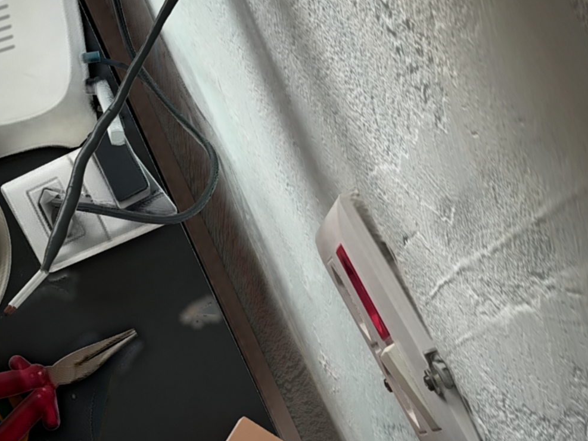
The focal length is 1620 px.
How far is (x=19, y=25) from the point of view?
1.201 metres

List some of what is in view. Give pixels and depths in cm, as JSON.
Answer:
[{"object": "dark grey cable", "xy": [116, 107], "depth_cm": 73.4}, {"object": "red handled pliers", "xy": [27, 375], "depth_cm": 117.2}]

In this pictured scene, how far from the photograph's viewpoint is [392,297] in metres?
0.697

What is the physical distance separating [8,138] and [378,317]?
0.538 meters

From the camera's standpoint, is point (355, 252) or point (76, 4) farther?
point (76, 4)

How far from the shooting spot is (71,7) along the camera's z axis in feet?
3.972

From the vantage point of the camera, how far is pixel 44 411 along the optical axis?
117.3 cm

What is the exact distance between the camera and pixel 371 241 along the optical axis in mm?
699

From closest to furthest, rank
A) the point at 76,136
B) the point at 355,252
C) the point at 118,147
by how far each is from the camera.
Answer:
the point at 355,252, the point at 118,147, the point at 76,136

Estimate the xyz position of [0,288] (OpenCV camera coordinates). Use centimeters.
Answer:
(-18.2, 4.2, 100.3)

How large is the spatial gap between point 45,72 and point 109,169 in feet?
0.367

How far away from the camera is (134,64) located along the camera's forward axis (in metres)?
0.741

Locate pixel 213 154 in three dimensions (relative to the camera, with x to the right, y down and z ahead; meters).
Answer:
(-0.058, -0.048, 1.176)

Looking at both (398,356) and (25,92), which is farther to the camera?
(25,92)

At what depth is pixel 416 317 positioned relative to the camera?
69.5cm

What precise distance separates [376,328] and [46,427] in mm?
489

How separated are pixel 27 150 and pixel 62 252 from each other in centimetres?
9.1

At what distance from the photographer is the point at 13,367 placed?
1177mm
